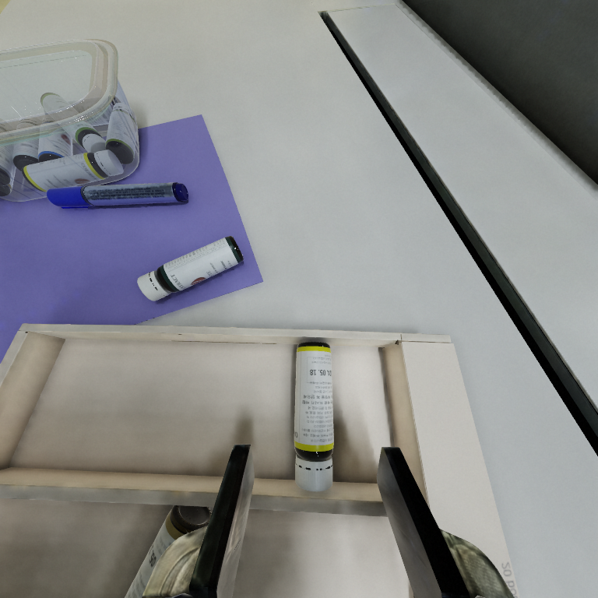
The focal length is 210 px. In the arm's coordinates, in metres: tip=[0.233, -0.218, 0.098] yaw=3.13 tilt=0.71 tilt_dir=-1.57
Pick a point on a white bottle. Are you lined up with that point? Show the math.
White bottle: at (310, 399)
Spot straight below the gripper: (312, 438)
Offset right in the picture: about -0.001 m
Offset up in the picture: about 0.020 m
Picture right, in the arm's axes = (cos(yaw), sin(yaw)) = (cos(3.13), sin(3.13)) = (-1.000, 0.012)
Picture up, in the arm's axes = (-sin(yaw), cos(yaw)) = (-0.012, -1.000)
Move = offset right * picture right + offset up * picture up = -0.001 * (-1.000, 0.012) + 0.020 * (-0.012, -1.000) = (0.001, -0.020) m
Goal = tip + move = (0.233, -0.218) + (0.001, -0.020) = (0.234, -0.238) m
Distance to move = sqrt(0.001^2 + (-0.020)^2) = 0.02002 m
Lined up (within 0.02 m)? 0.02002 >= 0.02, so no
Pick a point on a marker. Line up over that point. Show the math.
Marker: at (162, 190)
Spot straight below the gripper: (312, 438)
Offset right in the picture: about -0.138 m
Offset up in the picture: about 0.197 m
Picture right, in the arm's axes = (cos(yaw), sin(yaw)) = (cos(3.13), sin(3.13)) = (-1.000, 0.012)
Picture up, in the arm's axes = (-sin(yaw), cos(yaw)) = (-0.012, -1.000)
Move = offset right * picture right + offset up * picture up = -0.138 * (-1.000, 0.012) + 0.197 * (-0.012, -1.000) = (0.136, -0.199) m
Goal = tip + move = (0.233, -0.218) + (0.136, -0.199) = (0.369, -0.417) m
Distance to move = sqrt(0.136^2 + (-0.199)^2) = 0.241 m
Lined up to begin with (within 0.02 m)? 0.241 >= 0.02, so no
